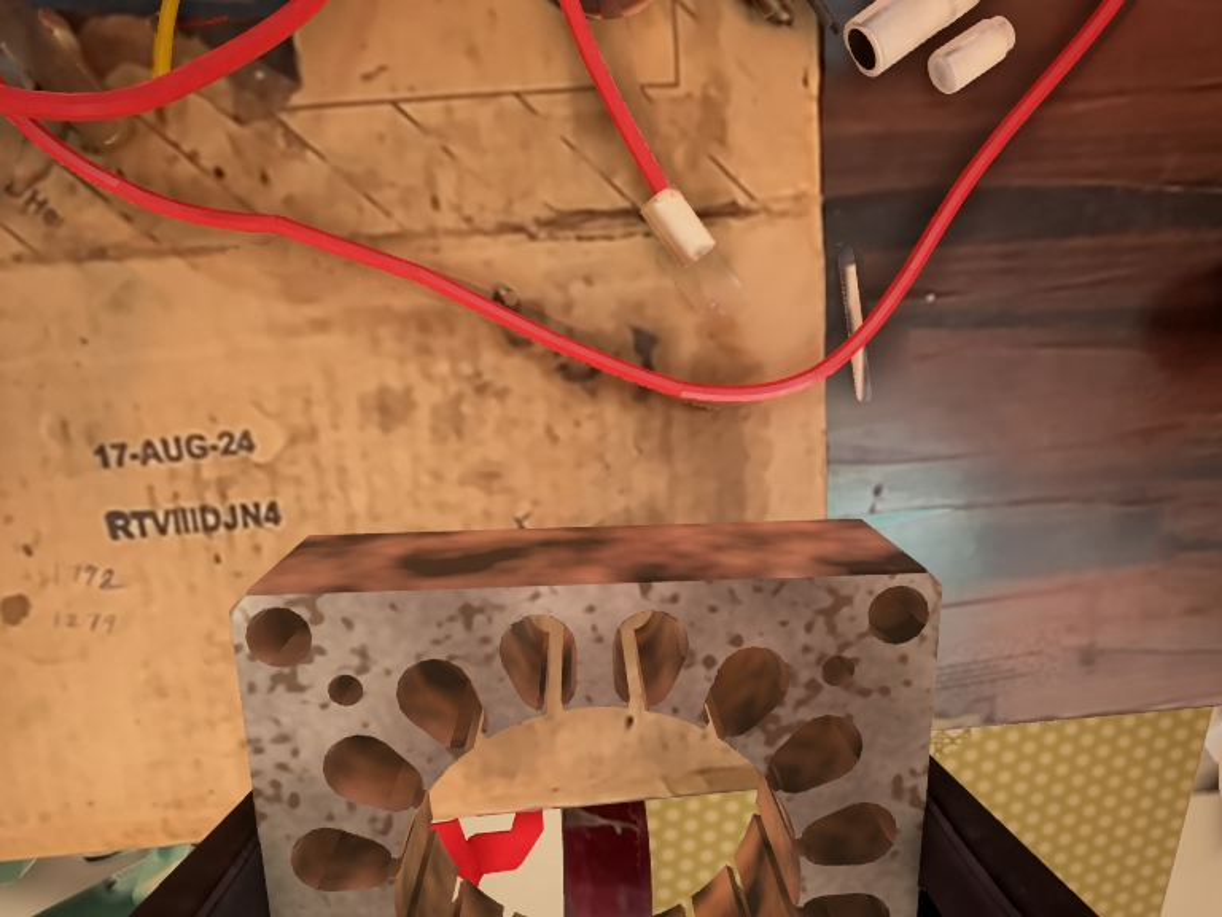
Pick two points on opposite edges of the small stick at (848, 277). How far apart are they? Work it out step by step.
True size ~ 2.2 cm
Opposite edges: (844, 246), (855, 330)
Size in the image = sqrt((855 - 844)**2 + (330 - 246)**2) = 85 px
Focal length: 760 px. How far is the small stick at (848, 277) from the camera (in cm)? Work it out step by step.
Depth = focal length * true size / size in the image = 760 * 2.2 / 85 = 19.7 cm
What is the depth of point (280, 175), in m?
0.186
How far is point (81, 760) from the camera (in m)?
0.214
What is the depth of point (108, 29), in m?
0.178
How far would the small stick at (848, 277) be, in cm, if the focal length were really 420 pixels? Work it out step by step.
Depth = focal length * true size / size in the image = 420 * 2.2 / 85 = 10.9 cm
